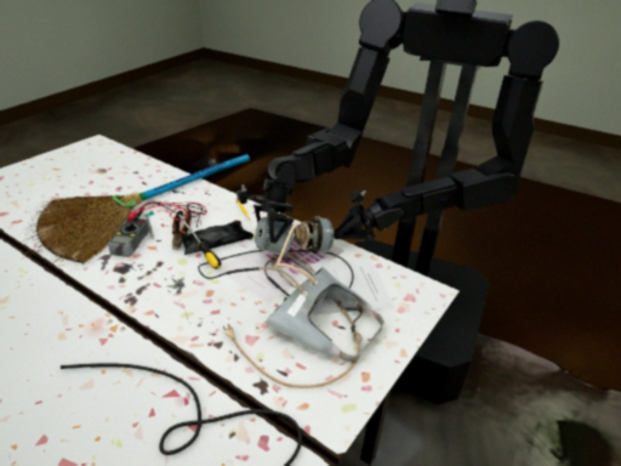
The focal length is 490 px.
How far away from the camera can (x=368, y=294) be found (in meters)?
1.241

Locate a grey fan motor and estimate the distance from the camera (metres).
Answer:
(317, 236), 1.308 metres

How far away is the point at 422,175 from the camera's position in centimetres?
168.4

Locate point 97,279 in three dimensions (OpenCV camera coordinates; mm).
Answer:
(-536, 118, 1235)

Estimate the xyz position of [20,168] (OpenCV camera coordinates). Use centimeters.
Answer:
(-100.0, -22.3, 168.8)

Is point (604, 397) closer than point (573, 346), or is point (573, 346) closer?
point (604, 397)

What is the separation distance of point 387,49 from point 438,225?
25.51 inches

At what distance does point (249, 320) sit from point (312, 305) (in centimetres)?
16.2

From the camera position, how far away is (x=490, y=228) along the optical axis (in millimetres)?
2877

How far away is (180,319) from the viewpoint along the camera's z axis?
1.135m

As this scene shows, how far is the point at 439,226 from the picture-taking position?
5.812 ft

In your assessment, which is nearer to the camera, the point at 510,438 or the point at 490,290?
the point at 510,438

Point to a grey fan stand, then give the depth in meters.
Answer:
(297, 313), 1.074 meters

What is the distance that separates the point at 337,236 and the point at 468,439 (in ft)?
3.106

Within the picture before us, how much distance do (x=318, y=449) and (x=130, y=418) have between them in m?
0.356

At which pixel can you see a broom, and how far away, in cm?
(87, 234), 136.6 cm

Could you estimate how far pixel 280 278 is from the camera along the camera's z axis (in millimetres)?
1274

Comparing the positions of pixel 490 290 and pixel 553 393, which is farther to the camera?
pixel 490 290

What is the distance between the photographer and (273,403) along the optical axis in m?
0.962

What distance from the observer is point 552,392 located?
6.313 ft
